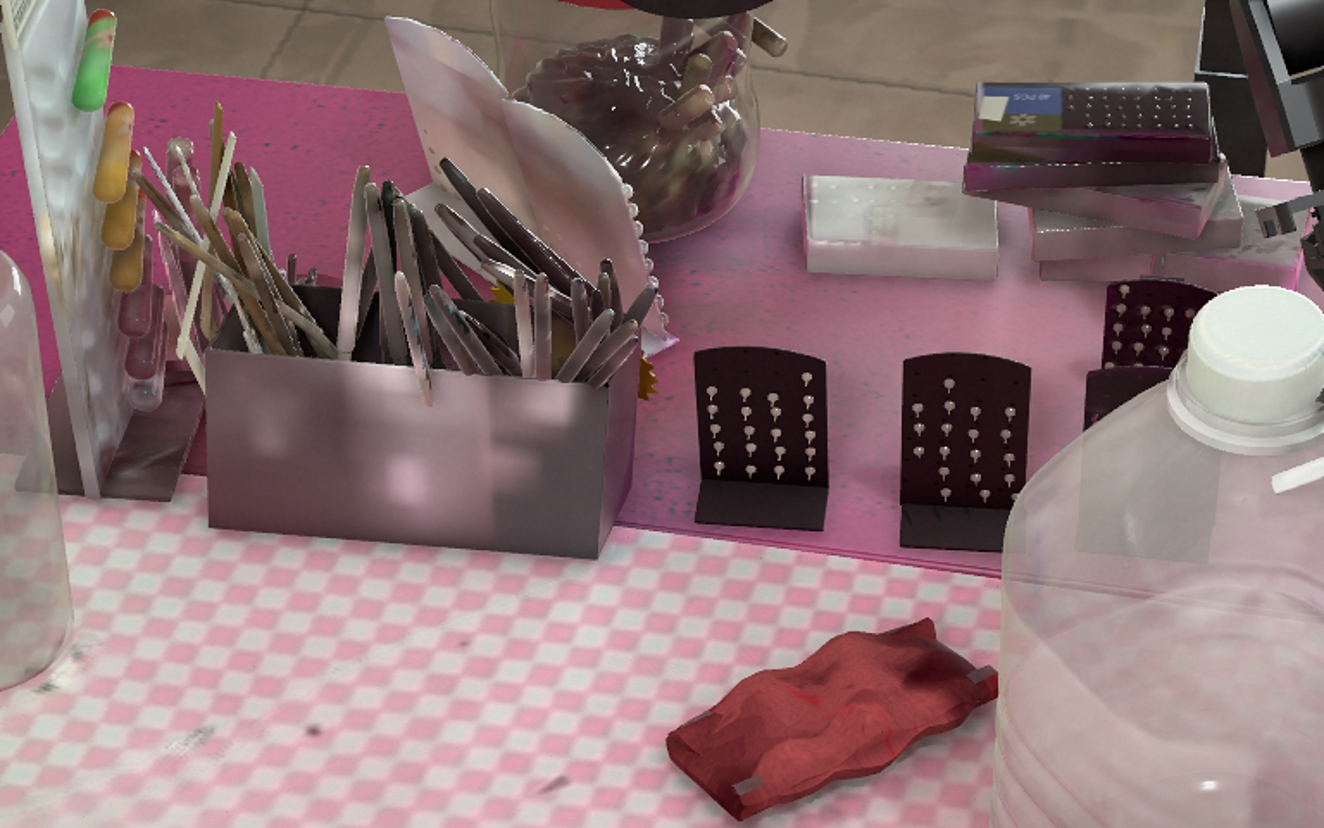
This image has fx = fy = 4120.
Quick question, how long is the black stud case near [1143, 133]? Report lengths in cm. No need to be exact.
Approx. 12 cm
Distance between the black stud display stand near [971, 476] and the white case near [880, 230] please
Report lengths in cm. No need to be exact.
Approx. 21 cm
